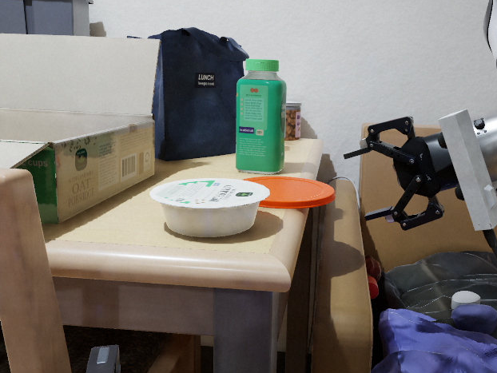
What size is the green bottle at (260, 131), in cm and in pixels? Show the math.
Actual size ~ 17.9 cm
Opposite edges: (260, 174), (261, 71)
Size in the image = sqrt((261 - 260)**2 + (174 - 71)**2) = 103 px
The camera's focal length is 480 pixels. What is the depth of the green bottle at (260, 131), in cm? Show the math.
Distance from the camera = focal length * actual size / size in the image = 480 * 17.9 / 103 = 83.4 cm
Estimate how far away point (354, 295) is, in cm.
62.7
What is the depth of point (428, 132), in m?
1.132
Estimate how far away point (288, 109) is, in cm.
124.5
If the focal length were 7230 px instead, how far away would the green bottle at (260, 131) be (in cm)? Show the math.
Distance from the camera = focal length * actual size / size in the image = 7230 * 17.9 / 103 = 1256.5 cm
